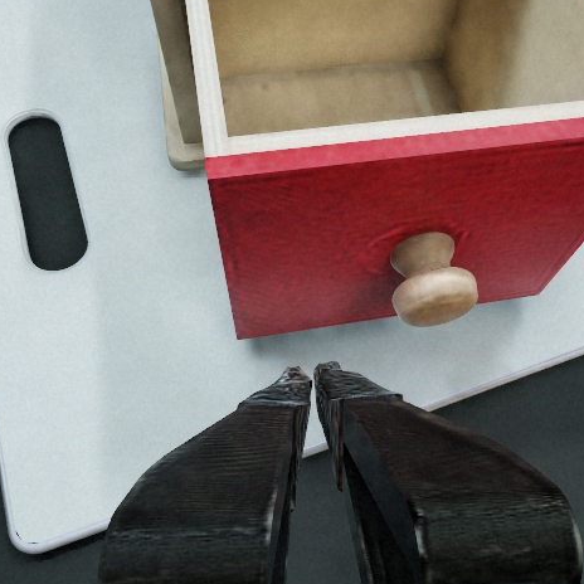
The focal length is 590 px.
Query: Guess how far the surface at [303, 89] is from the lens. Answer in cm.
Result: 25.6 cm
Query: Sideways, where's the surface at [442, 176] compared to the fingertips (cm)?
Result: 3.3 cm to the right
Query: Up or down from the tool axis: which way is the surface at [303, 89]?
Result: up
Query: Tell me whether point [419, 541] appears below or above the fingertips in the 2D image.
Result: below
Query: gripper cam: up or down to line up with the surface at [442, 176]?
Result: up
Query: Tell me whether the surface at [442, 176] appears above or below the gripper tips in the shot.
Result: above
